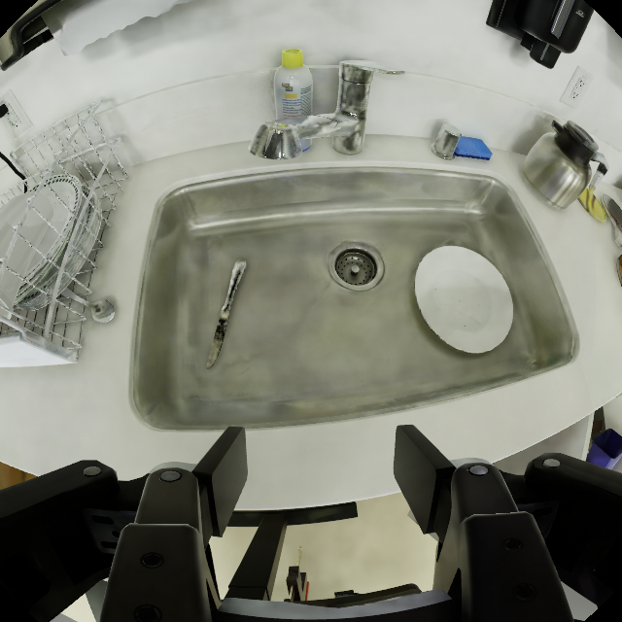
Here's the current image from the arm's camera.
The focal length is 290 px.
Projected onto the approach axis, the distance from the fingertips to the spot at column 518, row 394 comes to 223 mm.
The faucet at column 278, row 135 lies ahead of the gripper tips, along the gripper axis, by 138 mm.
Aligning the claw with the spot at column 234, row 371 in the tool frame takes 134 mm to the left and 34 mm down.
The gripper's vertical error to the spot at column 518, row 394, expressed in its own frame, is 55 mm down.
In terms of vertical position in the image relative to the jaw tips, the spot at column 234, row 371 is further up.
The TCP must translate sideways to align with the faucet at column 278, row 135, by 36 mm to the left.
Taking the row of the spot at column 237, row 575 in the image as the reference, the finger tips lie above it.
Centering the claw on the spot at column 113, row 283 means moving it 317 mm to the left and 108 mm up.
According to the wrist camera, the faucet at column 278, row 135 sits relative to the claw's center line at 232 mm up.
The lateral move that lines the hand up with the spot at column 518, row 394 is 289 mm to the right.
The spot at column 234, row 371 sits 398 mm from the gripper's fingertips.
